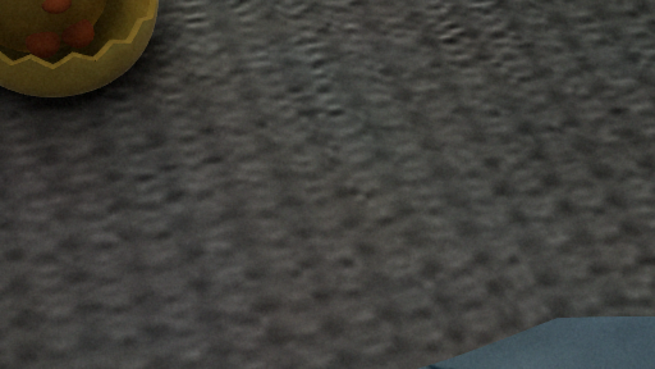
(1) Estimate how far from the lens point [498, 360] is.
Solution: 26.9 centimeters
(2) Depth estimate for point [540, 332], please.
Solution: 27.4 centimeters
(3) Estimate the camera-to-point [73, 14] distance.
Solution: 30.3 centimeters
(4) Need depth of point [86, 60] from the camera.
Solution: 29.5 centimeters
